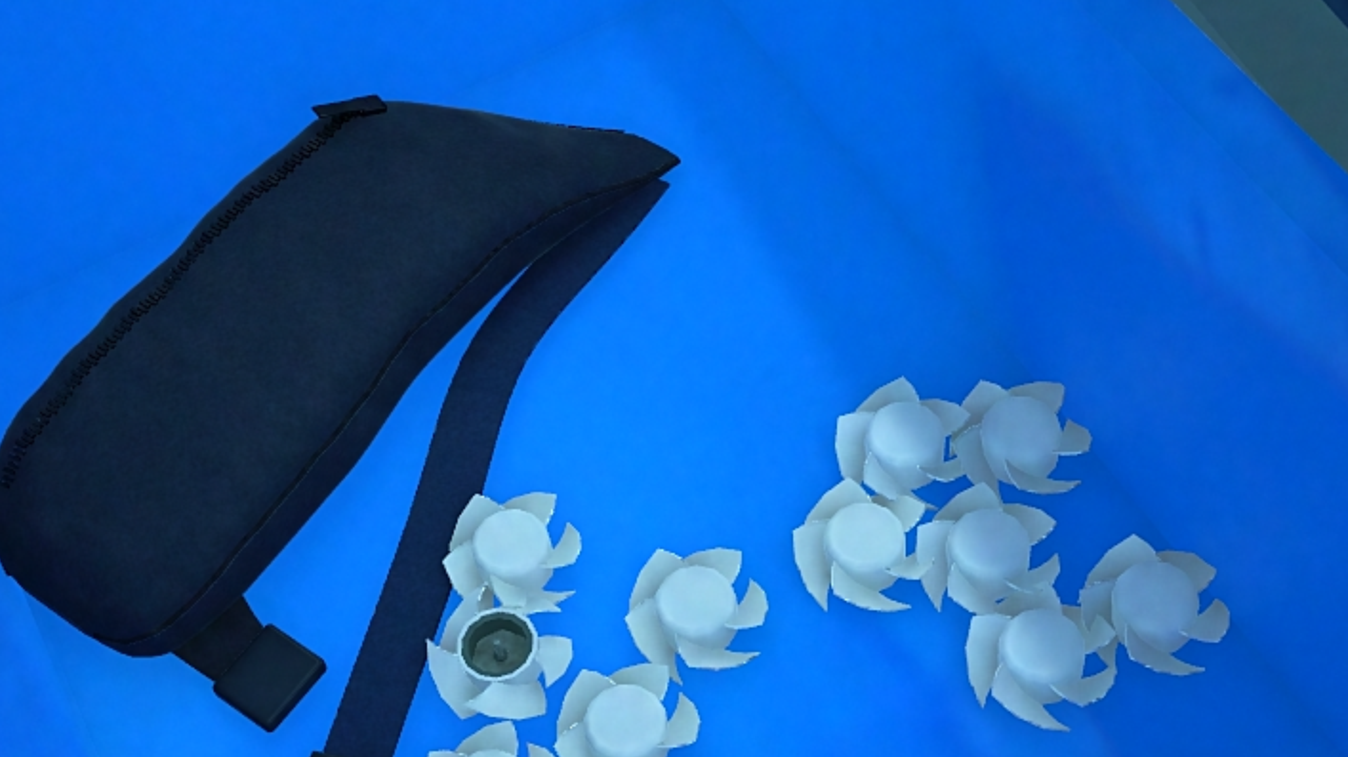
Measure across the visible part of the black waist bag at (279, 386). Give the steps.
Physical size ≈ 22.4 cm
Endpoints: (101, 642), (473, 108)
Size in pixels = √((473 − 101)² + (642 − 108)²) = 651 px
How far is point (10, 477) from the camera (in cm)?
65.2
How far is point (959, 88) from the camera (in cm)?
62.7
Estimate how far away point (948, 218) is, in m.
0.682
